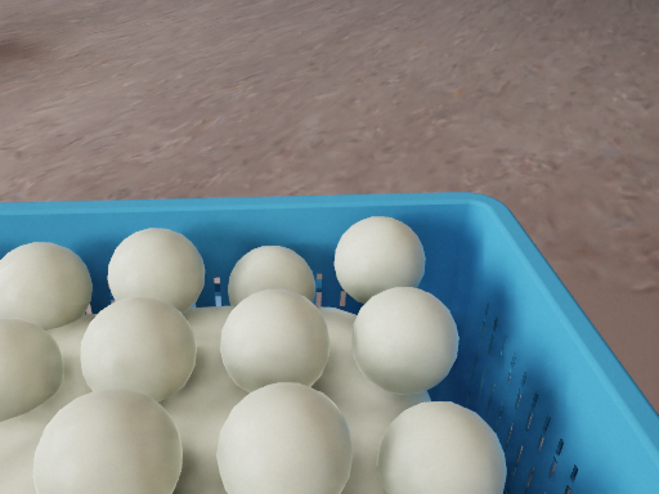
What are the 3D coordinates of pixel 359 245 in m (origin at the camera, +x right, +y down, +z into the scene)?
(0.019, -0.001, 0.413)

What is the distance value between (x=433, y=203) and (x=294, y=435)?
24.5cm

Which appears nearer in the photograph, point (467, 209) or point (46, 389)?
point (46, 389)

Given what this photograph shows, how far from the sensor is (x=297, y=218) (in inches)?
18.12

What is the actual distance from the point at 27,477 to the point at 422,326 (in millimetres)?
204

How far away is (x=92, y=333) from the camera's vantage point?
0.335 metres

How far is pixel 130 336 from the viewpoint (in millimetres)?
328

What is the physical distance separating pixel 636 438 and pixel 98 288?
36.2cm

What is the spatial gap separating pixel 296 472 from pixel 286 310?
0.319 ft

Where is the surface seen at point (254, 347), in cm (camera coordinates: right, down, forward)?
(-3.9, 5.2, 33.3)

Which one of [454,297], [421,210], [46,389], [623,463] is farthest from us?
[454,297]

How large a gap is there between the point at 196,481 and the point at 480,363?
0.840 feet

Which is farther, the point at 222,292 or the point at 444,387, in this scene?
the point at 444,387

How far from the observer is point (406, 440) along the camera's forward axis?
0.965 feet

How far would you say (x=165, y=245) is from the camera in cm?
40.2

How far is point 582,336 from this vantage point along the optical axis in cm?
34.1

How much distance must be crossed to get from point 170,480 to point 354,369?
134 millimetres

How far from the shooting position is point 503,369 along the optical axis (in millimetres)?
437

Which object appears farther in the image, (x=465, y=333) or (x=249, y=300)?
(x=465, y=333)

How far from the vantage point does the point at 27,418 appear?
13.02 inches

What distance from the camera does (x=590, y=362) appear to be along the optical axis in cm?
32.6

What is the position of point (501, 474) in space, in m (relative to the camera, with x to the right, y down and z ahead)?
(0.078, 0.103, 0.293)

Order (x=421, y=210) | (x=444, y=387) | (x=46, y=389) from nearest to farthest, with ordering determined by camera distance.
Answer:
(x=46, y=389)
(x=421, y=210)
(x=444, y=387)
